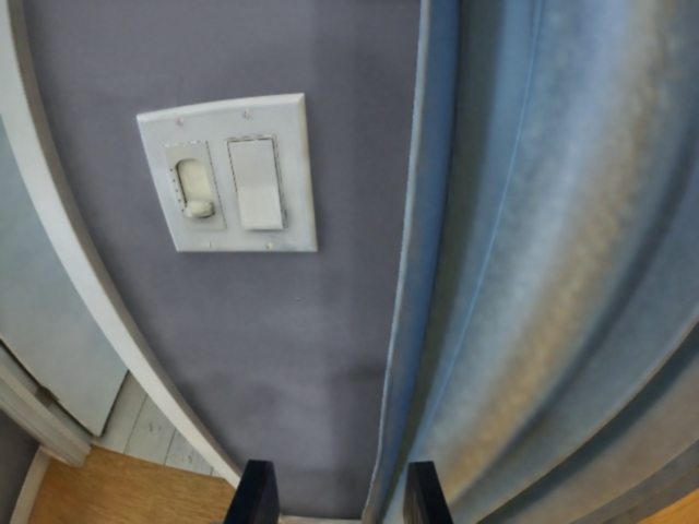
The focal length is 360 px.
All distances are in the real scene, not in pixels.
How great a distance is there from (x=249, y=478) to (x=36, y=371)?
1305 mm

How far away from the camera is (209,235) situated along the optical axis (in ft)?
0.82

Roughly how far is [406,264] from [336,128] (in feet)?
0.31

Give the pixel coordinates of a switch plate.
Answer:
[188, 130]

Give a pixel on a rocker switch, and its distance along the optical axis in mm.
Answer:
(257, 176), 218 mm

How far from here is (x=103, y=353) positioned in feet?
4.01

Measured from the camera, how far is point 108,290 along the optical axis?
0.29 metres

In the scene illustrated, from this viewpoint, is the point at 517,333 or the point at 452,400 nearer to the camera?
the point at 517,333

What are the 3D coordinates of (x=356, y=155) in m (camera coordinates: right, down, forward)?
(0.004, -0.066, 0.214)

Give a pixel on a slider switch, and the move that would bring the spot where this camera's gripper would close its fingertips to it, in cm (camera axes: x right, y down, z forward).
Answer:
(204, 205), offset (-9.7, -10.4, 14.1)

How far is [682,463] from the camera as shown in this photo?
326 millimetres

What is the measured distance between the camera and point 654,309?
114 millimetres

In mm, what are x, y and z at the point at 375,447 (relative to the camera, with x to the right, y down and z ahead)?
(38, 278, 487)

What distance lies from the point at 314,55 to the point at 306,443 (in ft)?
1.65

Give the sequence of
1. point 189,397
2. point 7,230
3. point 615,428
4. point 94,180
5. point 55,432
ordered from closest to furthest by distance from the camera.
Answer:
point 94,180 < point 615,428 < point 189,397 < point 7,230 < point 55,432

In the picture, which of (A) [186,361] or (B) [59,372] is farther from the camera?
(B) [59,372]

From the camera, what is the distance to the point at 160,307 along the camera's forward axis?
1.021ft

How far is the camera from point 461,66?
150 mm

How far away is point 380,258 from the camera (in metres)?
0.26

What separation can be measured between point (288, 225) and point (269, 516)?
191mm
